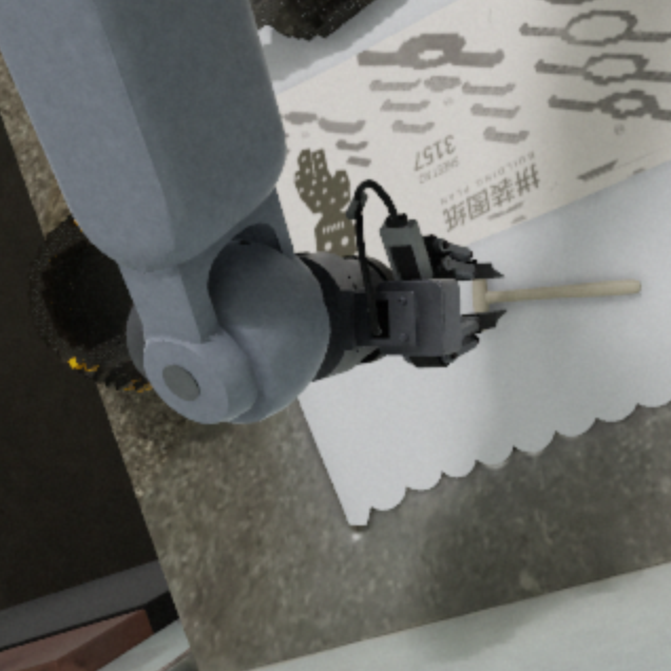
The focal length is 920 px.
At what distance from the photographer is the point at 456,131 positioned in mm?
761

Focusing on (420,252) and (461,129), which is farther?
(461,129)

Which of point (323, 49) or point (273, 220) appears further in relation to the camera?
point (323, 49)

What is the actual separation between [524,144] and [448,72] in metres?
0.088

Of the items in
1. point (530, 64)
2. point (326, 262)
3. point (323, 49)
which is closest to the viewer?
point (326, 262)

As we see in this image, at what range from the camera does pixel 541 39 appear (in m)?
0.726

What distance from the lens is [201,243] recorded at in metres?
0.429

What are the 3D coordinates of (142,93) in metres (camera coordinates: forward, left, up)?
(0.381, 0.077, 0.097)

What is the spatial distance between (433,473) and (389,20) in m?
0.388

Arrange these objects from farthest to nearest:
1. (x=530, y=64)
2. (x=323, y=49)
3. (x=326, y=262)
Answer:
(x=323, y=49) → (x=530, y=64) → (x=326, y=262)

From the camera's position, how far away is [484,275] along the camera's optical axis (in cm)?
69.5

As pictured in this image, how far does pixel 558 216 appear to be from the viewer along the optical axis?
0.735 metres

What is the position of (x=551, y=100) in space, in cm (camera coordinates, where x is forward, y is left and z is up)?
(72.7, -17.2, 18.7)

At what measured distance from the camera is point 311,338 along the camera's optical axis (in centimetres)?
47.8

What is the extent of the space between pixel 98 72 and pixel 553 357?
47.5cm

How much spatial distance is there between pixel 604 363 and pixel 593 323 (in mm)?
33

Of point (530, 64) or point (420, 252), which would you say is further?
point (530, 64)

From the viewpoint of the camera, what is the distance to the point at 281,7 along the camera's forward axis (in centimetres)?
77.9

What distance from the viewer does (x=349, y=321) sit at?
518 mm

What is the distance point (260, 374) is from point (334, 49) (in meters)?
0.432

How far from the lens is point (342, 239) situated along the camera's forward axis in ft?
2.641

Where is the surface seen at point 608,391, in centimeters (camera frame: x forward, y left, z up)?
(72.9, -22.0, -4.5)

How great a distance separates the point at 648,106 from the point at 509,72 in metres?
0.114
